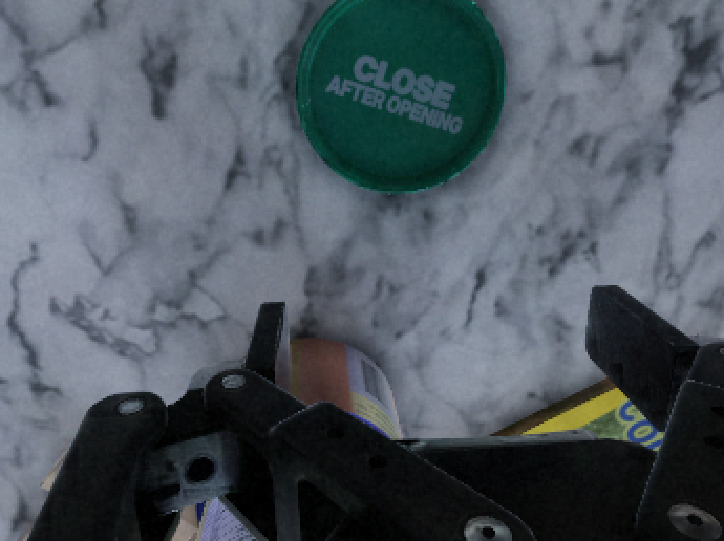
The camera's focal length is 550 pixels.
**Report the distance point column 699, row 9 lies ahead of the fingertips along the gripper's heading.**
8.7 cm

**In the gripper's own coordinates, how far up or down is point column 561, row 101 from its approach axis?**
up 5.4 cm

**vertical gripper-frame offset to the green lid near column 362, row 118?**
up 4.8 cm

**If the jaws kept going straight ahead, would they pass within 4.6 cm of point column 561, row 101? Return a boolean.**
false

